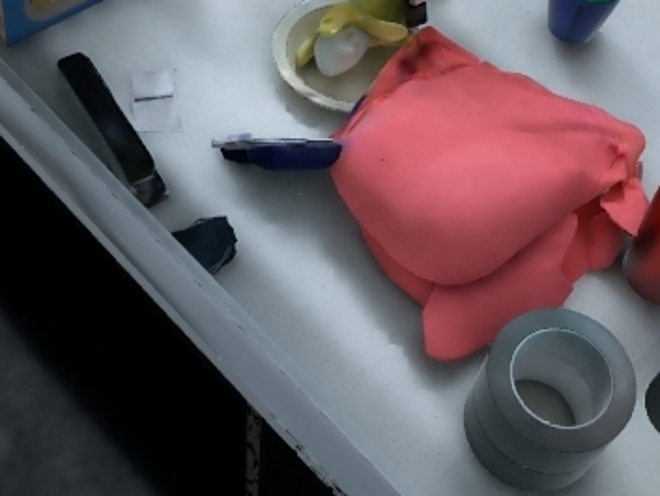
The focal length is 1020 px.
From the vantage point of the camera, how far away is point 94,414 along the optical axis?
1.74 metres

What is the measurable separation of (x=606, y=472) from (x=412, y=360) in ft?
0.60

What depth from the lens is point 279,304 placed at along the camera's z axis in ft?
2.92

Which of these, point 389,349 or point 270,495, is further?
point 270,495

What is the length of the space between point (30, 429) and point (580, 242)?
1.11m

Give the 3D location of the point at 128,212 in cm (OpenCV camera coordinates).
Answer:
(-15.6, -2.8, 81.1)

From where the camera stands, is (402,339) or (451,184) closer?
(451,184)

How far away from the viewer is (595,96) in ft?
3.37

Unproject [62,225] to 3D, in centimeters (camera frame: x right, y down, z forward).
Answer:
(-28.9, -2.6, 114.5)

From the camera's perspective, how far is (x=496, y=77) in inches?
36.38

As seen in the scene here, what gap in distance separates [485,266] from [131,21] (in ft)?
1.47

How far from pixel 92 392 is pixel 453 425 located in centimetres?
104.4

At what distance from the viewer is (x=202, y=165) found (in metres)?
0.95

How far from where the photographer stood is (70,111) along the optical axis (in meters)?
0.97

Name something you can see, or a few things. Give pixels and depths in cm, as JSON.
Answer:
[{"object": "small white scrap", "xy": [161, 113], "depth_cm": 97.7}, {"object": "red coral cloth", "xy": [483, 225], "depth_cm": 81.4}, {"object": "hollow grey cylinder", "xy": [606, 390], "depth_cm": 77.6}, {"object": "yellow plush toy", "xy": [371, 12], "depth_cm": 97.7}, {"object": "dark blue cup", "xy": [567, 21], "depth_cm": 102.1}]

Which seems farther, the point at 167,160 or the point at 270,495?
the point at 270,495

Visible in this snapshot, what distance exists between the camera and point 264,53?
1022 mm

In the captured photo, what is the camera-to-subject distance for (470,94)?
0.89 m
